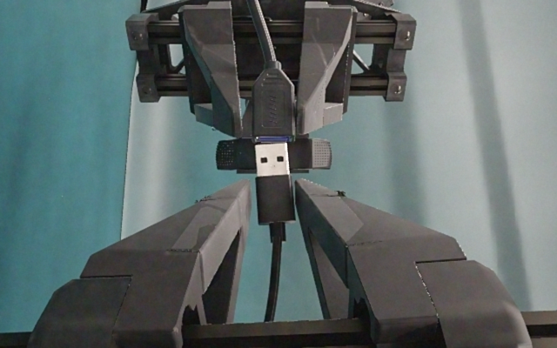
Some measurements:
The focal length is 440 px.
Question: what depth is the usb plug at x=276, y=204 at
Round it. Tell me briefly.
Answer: Roughly 16 centimetres from the viewpoint.

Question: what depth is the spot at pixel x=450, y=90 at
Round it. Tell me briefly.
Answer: Roughly 75 centimetres from the viewpoint.

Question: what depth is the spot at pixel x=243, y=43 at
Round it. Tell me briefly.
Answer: Roughly 23 centimetres from the viewpoint.

